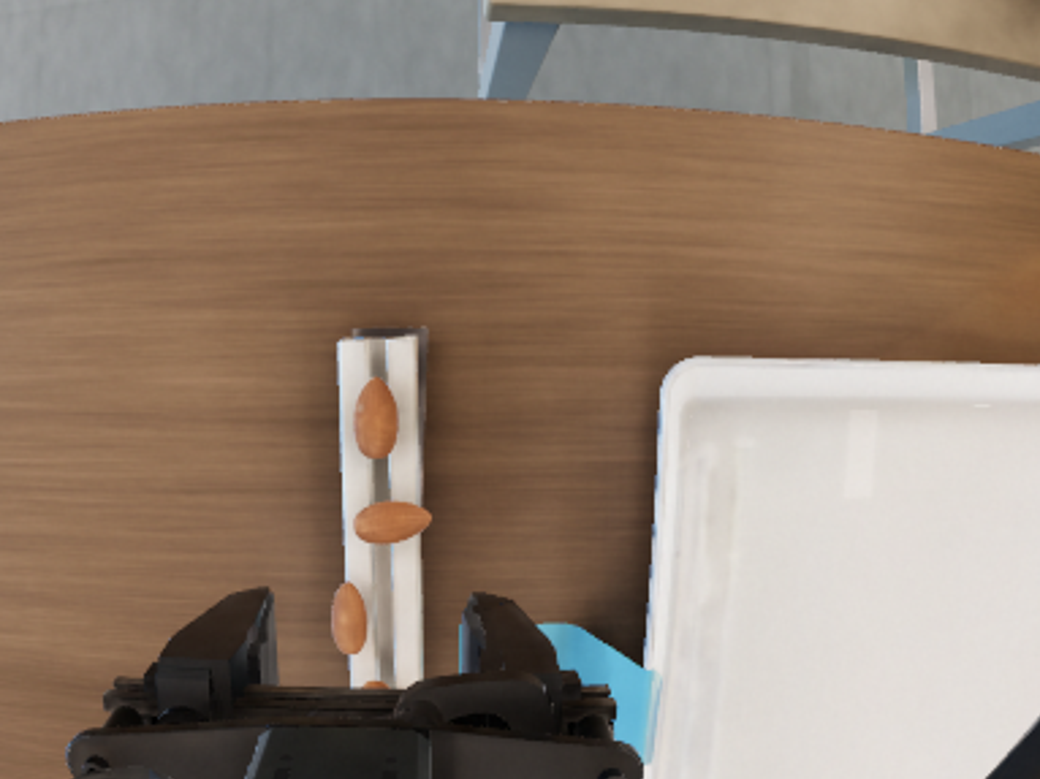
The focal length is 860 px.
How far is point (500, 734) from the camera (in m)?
0.137
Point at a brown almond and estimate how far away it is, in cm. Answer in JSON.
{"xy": [367, 411], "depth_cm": 21.1}
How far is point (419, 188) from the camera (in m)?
0.232
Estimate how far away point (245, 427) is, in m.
0.241
